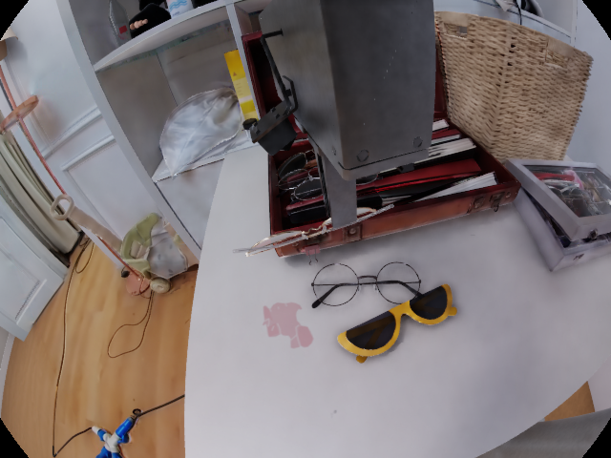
depth of the round glasses at [398, 278]
(Unit: cm) Digits only.
=> 27.0
Estimate the camera's range to the yellow half rim sunglasses at [372, 341]. (Unit: cm) Digits only.
=> 22.8
Could you estimate how far the surface at [355, 426] is from the camera? (Unit: cm) Digits only.
=> 18.2
Which is at less depth: the silvery white bag at [207, 108] or the surface at [488, 408]?
=> surface at [488, 408]
The surface at [162, 415] — depth? (Unit: cm) Digits only.
=> 75.5
What depth would a depth sensor at the camera report for the surface at [541, 266]? (Unit: cm) Digits only.
=> 23.6
Which is the more distant of the surface at [542, 115] and the surface at [342, 65]?
=> surface at [542, 115]
Give an estimate of the distance between the silvery white bag at [207, 108] and the round glasses at [398, 278]. (Unit: cm) Digits only.
=> 60.3
